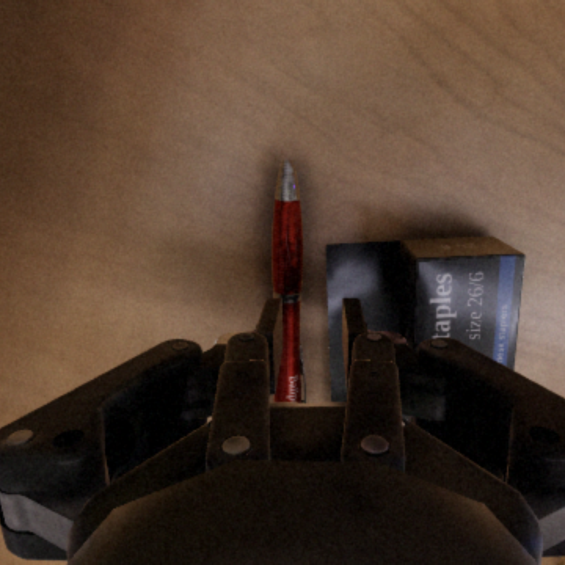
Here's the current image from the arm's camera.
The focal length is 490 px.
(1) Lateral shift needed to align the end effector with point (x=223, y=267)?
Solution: 3.8 centimetres left, more or less.
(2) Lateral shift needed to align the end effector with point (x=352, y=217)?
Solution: 1.6 centimetres right, more or less.
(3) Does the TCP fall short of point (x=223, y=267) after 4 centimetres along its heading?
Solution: No.
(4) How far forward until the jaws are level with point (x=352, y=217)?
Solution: Approximately 2.1 centimetres.
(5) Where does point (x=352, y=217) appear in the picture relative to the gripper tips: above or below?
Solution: Point (x=352, y=217) appears above the gripper tips in the picture.
